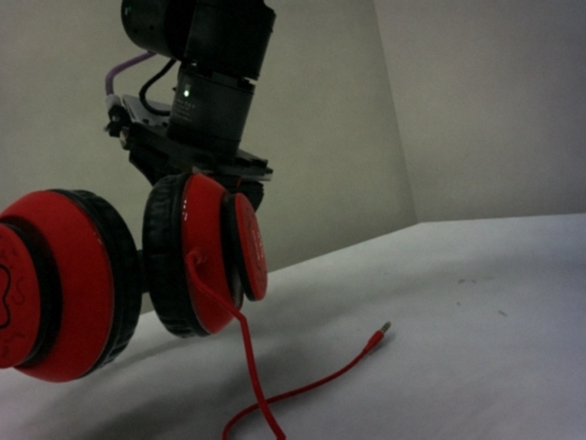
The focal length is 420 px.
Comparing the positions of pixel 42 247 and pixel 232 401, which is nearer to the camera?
pixel 42 247

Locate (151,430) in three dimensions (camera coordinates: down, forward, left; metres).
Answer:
(0.113, 0.222, 0.076)

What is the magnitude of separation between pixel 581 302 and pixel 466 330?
78mm

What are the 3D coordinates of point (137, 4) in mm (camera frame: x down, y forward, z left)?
(-165, 315, 119)

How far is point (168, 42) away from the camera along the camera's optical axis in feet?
1.024

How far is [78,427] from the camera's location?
24.1 cm

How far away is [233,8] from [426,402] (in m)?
0.258

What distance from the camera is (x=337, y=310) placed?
0.365m

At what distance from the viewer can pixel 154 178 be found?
0.331m

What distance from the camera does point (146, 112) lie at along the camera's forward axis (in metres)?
0.351

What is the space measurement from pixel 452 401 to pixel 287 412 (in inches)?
3.11

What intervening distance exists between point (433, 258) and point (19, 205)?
41.7 cm

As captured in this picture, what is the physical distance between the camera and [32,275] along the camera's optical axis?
0.153 metres

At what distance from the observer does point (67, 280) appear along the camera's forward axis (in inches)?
6.39

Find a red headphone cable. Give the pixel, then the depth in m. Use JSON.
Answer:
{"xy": [225, 305], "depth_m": 0.159}

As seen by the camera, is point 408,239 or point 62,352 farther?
point 408,239

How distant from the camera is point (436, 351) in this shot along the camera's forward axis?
25.0cm

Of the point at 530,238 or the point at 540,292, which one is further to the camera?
the point at 530,238
